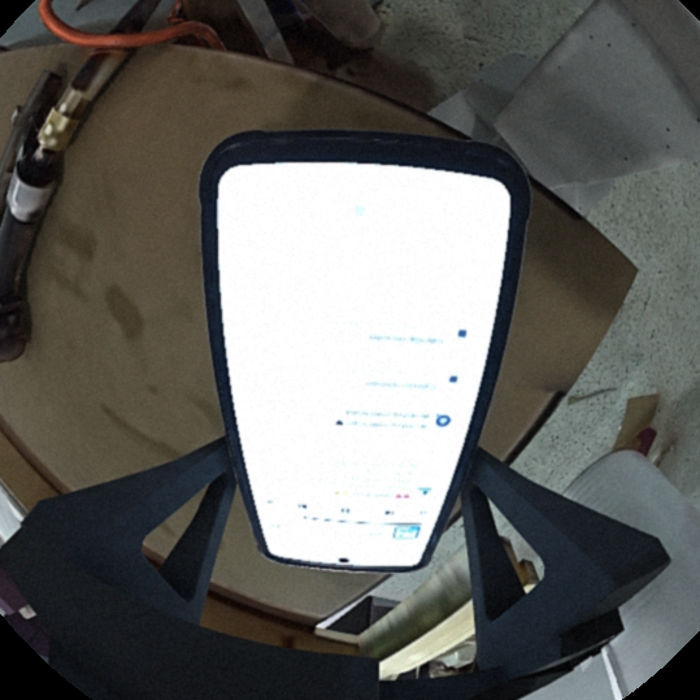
At what distance from the camera does the orange air hose @ column 208, row 34 appear in cm?

The orange air hose @ column 208, row 34 sits about 13.1 cm away.

For the brown scrap @ column 639, row 412 and the smartphone @ column 398, row 388, whose distance to the camera is larger?

The brown scrap, by depth.

Depth to the surface at column 331, row 156, please. In cm, please.

I'd say 6.0 cm.

Is distance camera to the surface at column 227, row 611 smaller than 10 cm? Return a boolean.

False

